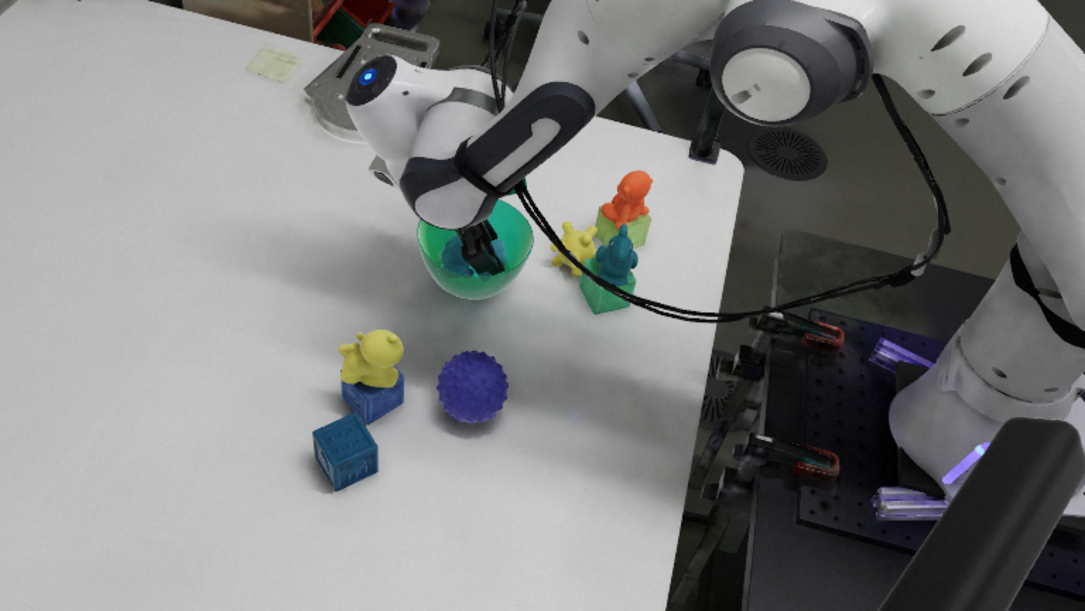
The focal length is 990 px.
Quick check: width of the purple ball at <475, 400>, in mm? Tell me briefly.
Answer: Around 81 mm across.
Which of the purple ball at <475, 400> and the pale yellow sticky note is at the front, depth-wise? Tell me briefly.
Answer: It looks like the purple ball is nearer.
